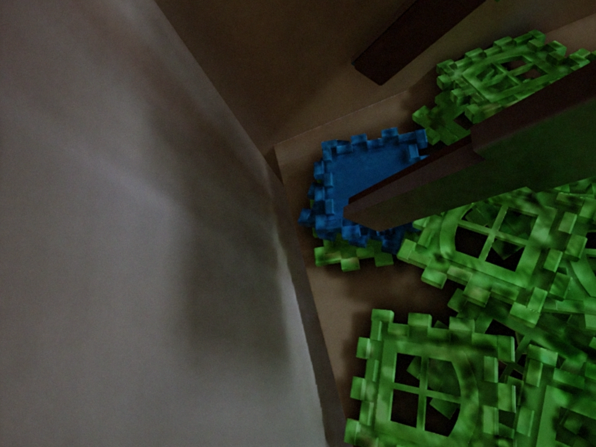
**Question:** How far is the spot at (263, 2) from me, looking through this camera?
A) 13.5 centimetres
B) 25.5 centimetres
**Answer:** A)

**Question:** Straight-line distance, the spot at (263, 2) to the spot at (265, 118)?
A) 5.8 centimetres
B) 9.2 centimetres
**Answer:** A)

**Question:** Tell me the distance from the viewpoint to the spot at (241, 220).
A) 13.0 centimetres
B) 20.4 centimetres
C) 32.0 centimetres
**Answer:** A)

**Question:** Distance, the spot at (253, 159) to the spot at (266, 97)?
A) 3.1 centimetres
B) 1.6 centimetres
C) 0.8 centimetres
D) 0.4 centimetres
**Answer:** A)

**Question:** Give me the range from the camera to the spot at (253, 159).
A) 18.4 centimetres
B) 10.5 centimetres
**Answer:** A)

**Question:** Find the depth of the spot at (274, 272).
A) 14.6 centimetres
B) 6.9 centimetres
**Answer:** A)

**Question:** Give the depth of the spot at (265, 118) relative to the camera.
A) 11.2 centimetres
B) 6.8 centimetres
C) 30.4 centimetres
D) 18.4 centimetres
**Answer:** D)

